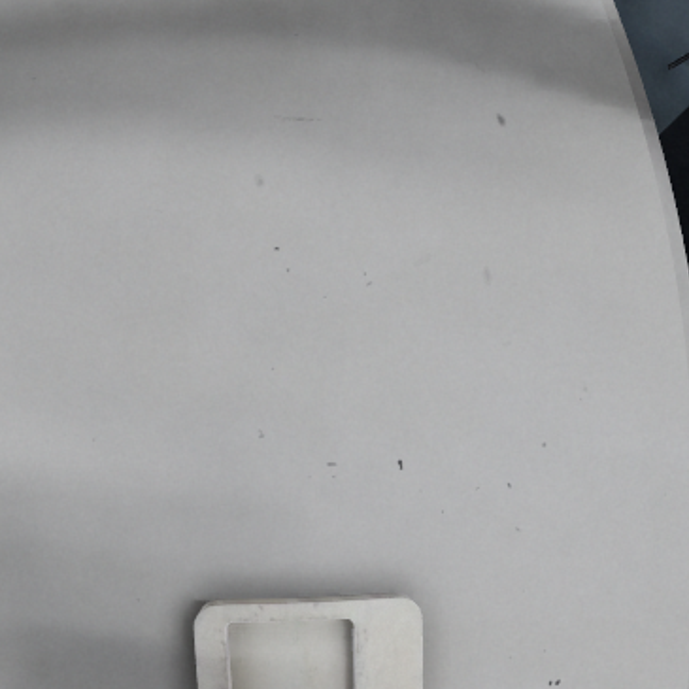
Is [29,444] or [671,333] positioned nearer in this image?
[29,444]

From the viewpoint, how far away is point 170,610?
145 millimetres

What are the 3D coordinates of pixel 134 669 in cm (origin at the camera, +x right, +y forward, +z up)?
(-5.9, 14.0, -9.1)

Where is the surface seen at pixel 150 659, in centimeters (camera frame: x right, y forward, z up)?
(-5.5, 14.1, -8.8)

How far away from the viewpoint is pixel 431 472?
161mm

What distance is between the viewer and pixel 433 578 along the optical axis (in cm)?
15.4

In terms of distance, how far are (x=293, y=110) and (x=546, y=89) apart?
95 mm

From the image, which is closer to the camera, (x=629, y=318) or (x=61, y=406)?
(x=61, y=406)

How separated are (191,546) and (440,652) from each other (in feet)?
0.254

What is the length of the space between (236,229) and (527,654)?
0.509ft

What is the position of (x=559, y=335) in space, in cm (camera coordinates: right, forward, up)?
(6.7, 17.5, 0.4)

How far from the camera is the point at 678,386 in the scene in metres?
0.175

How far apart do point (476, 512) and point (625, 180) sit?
130 millimetres

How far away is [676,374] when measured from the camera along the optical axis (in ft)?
0.578

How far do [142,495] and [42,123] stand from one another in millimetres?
132

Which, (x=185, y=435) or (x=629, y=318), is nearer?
(x=185, y=435)

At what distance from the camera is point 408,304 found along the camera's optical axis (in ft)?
0.564

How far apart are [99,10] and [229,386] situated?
159mm

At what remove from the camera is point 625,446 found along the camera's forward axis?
0.553ft

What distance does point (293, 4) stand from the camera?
0.195 m

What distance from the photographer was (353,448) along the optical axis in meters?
0.161
